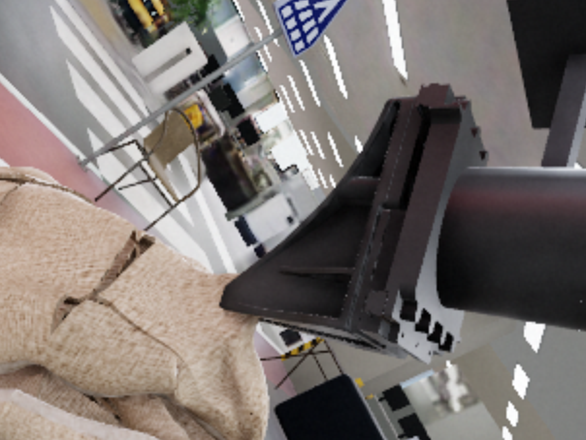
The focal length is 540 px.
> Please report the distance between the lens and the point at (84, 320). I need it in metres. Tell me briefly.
The depth is 0.232 m.
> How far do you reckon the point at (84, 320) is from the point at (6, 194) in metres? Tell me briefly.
Looks like 0.103 m.
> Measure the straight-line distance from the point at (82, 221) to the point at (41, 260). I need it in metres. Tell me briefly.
Looks like 0.030 m.
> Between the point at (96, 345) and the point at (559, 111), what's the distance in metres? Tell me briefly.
Just about 0.208 m.
